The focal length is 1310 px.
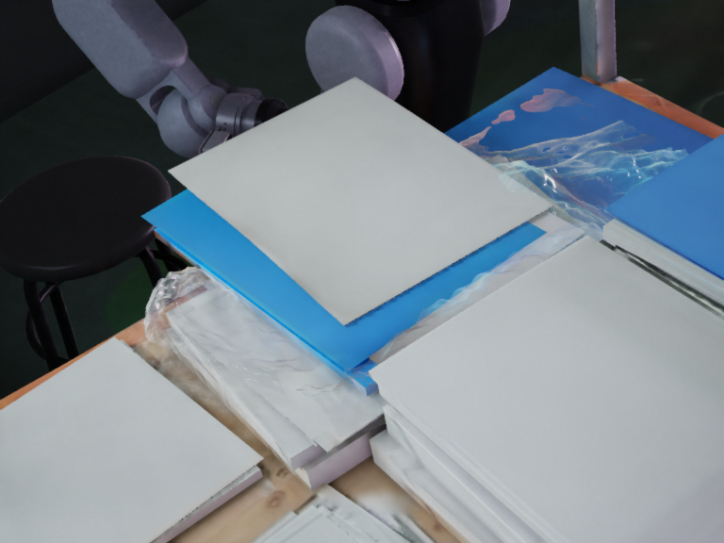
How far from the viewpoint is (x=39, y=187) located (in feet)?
7.029

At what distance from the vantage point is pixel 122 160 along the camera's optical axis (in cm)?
216.6

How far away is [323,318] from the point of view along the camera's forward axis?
1219 millimetres

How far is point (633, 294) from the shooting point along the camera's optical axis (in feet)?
3.656

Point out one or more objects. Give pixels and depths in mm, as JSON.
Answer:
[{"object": "blue sheet", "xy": [194, 229], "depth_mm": 1358}, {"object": "white board", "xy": [378, 183], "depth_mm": 1366}]

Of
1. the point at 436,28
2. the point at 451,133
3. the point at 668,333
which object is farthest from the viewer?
the point at 436,28

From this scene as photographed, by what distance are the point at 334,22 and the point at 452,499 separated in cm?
75.0

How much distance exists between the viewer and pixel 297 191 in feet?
4.518

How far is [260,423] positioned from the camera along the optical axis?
1.156 metres

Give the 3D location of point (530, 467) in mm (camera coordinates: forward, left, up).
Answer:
(988, -127, -148)

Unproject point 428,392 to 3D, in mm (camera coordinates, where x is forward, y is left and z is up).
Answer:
(1061, -54, -98)

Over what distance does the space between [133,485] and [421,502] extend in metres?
0.261

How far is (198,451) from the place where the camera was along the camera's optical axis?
1185 millimetres

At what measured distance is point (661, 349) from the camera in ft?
3.479

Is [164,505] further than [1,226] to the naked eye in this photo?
No

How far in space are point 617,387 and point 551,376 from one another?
0.054 meters

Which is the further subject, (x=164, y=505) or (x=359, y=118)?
(x=359, y=118)

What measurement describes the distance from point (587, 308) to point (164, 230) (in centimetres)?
47.9
